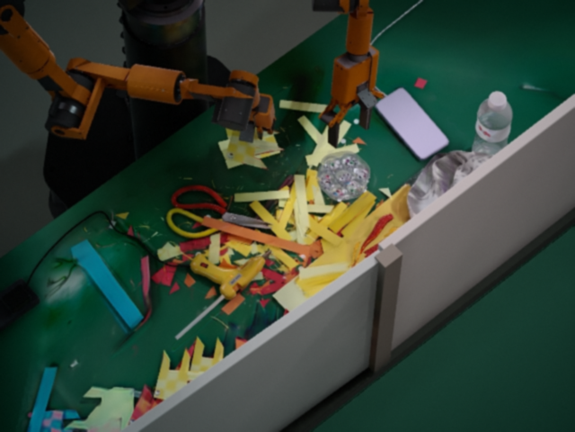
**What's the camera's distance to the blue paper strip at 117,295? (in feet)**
approx. 14.4 feet

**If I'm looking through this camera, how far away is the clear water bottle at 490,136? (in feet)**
approx. 14.4 feet

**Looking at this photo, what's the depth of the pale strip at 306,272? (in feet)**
approx. 14.4 feet

